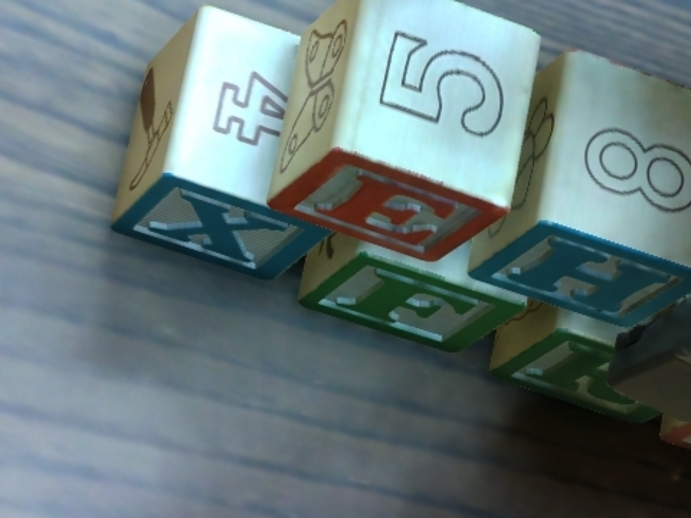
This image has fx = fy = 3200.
Camera-to-cream cube located at (419, 124) range? Roughly is fine. Tell me briefly.
48 centimetres or so.
What's the distance from my viewpoint to point (154, 58)? Roughly is fine. Tell me briefly.
53 centimetres or so.
What depth does the camera see point (193, 223) at? Roughly is fine. Tell me briefly.
It's roughly 51 centimetres from the lens.
please estimate depth for point (436, 484)
Roughly is fine. Tell me briefly.
The camera is 53 centimetres from point (436, 484).
Compute the norm of the vector from the cream cube located at (419, 124) to point (436, 484). Roughly is fine. Tell me briefly.
Straight line: 8 centimetres.
Depth estimate for point (580, 415), please. Roughly is fine. Tell me briefly.
Maybe 54 centimetres.
What distance separates point (445, 51) from the camera? Roughly is fine. Tell me briefly.
The camera is 48 centimetres from point (445, 51).
What's the camera depth reading for point (169, 366)? Roughly is fine. Tell me briefly.
52 centimetres, roughly.
